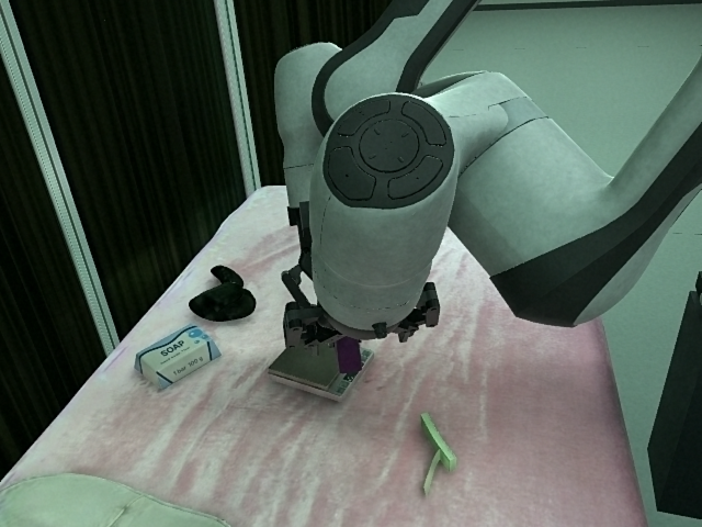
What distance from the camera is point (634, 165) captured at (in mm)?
310

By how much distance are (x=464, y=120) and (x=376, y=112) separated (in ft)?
0.17

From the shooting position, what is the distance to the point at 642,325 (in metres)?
2.05

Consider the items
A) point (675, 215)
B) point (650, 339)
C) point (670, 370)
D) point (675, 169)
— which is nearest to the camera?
point (675, 169)

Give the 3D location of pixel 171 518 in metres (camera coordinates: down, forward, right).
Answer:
(0.270, 0.626, -0.190)

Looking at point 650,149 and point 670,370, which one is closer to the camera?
point 650,149

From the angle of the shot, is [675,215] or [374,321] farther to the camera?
[374,321]

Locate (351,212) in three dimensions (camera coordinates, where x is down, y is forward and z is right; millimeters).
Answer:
(-27, 313, 0)

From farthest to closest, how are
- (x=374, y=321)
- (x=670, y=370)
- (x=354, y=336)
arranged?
(x=670, y=370) → (x=354, y=336) → (x=374, y=321)

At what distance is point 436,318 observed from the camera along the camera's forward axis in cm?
55.8

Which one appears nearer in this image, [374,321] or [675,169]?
[675,169]

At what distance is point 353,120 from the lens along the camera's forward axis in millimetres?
320

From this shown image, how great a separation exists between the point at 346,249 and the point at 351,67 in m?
0.27

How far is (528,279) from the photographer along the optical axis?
34.6 centimetres

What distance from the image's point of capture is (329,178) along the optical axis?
0.32 m

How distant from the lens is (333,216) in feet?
1.06

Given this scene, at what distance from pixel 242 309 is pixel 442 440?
387 mm

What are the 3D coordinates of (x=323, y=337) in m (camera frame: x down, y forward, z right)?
(0.068, 0.547, -0.026)

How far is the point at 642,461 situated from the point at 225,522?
4.371 feet

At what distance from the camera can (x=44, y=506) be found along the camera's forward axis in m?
0.63

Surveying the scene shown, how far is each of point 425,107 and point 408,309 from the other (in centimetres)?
16.8

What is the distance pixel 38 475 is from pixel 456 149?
628 mm

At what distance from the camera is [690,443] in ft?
3.00
